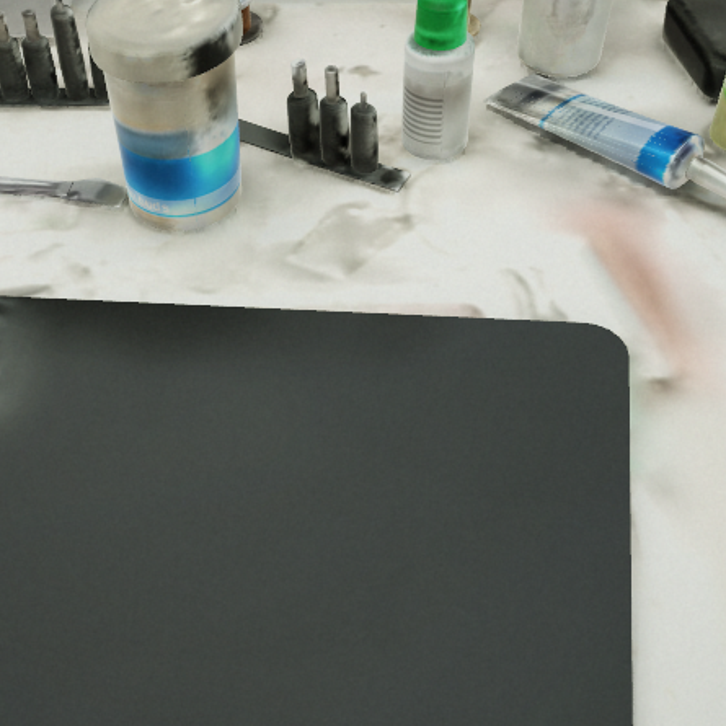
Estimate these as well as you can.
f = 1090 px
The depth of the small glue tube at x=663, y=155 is 41.6 centimetres.
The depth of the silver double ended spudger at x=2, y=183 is 42.9 centimetres.
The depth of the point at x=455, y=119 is 43.2 centimetres.
